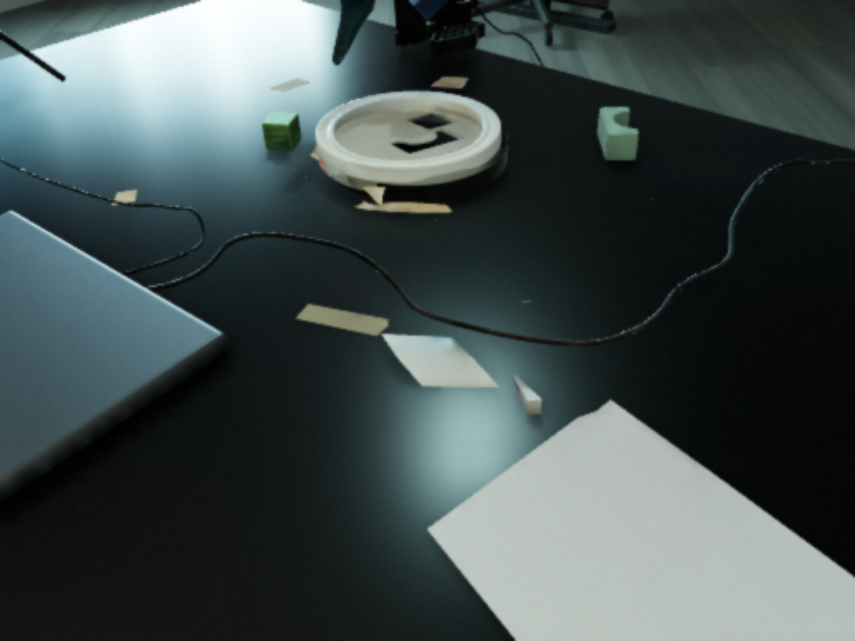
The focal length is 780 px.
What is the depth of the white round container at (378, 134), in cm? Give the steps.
True span ~ 19.0 cm
Edges: (317, 146), (507, 146)
Span in pixels = 507 - 317 = 190 px
Distance = focal length * true span / span in pixels = 780 * 19.0 / 190 = 78.0 cm
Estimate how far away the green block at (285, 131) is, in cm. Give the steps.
True span ~ 3.8 cm
Edges: (262, 131), (300, 131)
Span in pixels = 300 - 262 = 38 px
Distance = focal length * true span / span in pixels = 780 * 3.8 / 38 = 78.0 cm
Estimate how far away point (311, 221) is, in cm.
67.7
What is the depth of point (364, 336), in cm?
55.1
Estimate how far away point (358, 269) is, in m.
0.62
